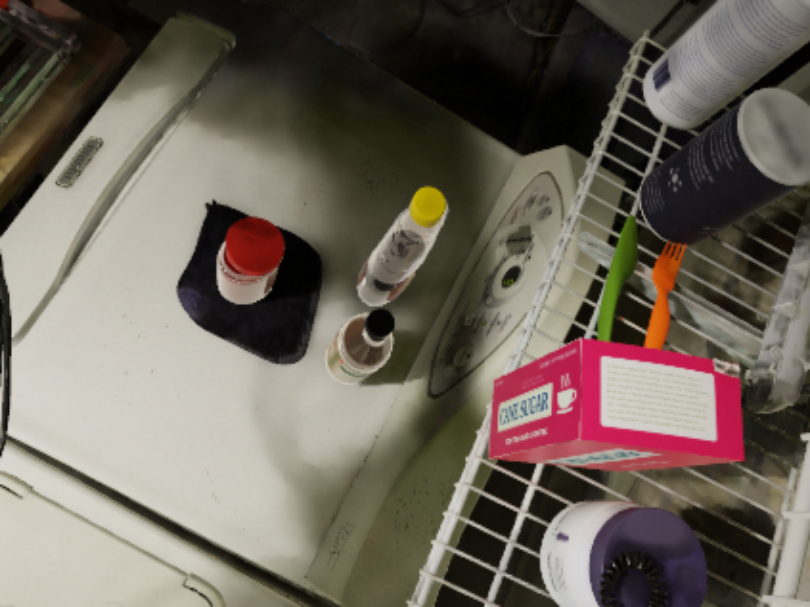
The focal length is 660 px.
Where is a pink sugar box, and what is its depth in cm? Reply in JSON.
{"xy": [652, 401], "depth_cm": 42.9}
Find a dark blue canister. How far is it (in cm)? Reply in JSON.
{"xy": [694, 200], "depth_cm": 57.6}
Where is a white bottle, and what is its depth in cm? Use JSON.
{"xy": [722, 66], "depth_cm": 58.4}
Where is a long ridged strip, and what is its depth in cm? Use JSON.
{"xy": [803, 267], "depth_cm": 65.6}
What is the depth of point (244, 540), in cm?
78.6
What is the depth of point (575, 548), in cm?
49.3
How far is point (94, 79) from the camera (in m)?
0.970
